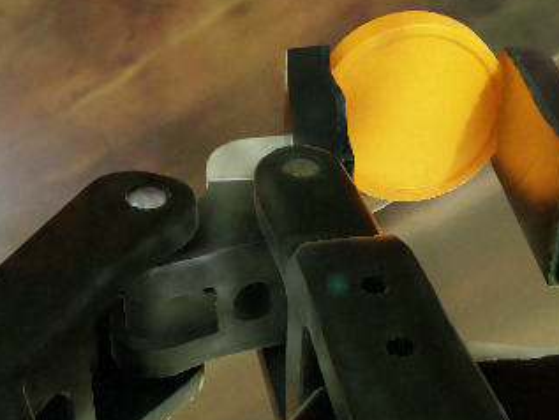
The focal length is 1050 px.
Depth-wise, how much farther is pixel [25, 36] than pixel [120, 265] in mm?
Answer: 173
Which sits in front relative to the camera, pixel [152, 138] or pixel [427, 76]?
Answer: pixel [427, 76]
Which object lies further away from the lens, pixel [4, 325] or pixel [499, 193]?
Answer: pixel [499, 193]
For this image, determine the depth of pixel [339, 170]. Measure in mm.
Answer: 125
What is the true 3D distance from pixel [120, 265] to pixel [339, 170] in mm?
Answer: 30
